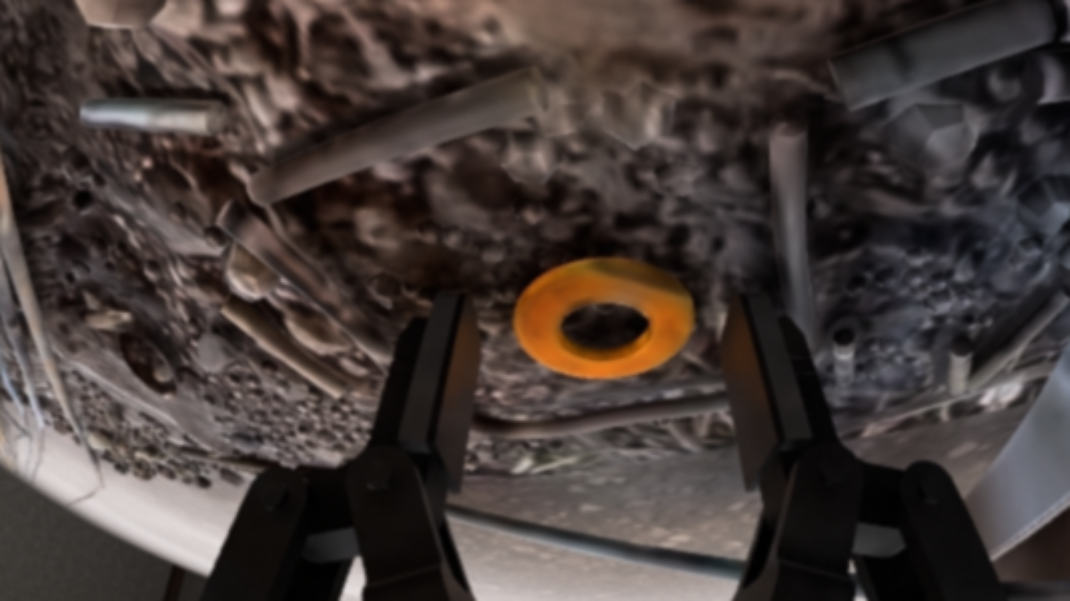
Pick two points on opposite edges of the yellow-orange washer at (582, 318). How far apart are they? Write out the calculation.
True size ≈ 4.0 cm
Opposite edges: (513, 318), (694, 318)
Size in pixels = 694 - 513 = 181 px
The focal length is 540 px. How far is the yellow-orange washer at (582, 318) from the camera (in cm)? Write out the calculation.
Distance = focal length * true size / size in pixels = 540 * 4.0 / 181 = 11.9 cm
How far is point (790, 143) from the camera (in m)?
0.074
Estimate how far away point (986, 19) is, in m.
0.050
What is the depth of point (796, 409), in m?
0.087
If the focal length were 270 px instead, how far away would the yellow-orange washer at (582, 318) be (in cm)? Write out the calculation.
Distance = focal length * true size / size in pixels = 270 * 4.0 / 181 = 6.0 cm
